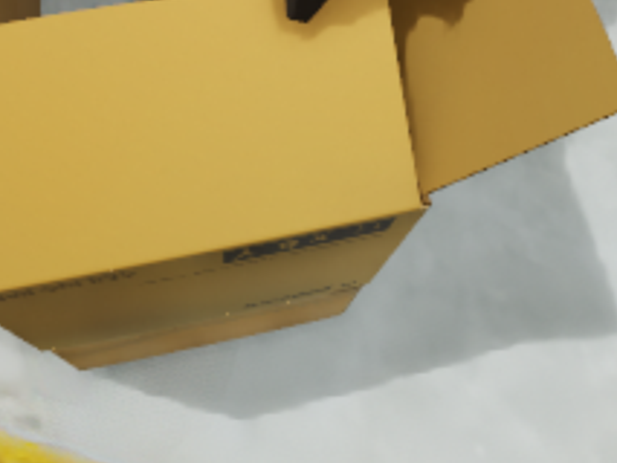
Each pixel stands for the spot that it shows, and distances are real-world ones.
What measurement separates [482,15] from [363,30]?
0.07 meters

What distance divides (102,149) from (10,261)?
0.258 feet

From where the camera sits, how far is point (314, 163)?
394mm

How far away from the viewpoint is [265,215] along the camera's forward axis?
39.2cm

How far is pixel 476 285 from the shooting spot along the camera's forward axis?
2.427 feet

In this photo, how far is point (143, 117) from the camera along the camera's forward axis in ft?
1.22

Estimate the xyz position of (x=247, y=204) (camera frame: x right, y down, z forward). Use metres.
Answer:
(-0.033, -0.014, 0.389)

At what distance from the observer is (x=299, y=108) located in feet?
1.27

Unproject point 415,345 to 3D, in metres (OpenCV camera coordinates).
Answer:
(0.105, 0.115, 0.714)

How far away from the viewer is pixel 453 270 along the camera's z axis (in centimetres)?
74.2

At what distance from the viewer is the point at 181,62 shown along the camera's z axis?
0.37 meters

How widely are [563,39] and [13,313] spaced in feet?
1.16

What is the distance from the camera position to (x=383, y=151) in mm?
400

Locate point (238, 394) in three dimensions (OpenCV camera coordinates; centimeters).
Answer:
(-6.9, 15.5, 68.2)

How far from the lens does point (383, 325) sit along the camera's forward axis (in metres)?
0.72
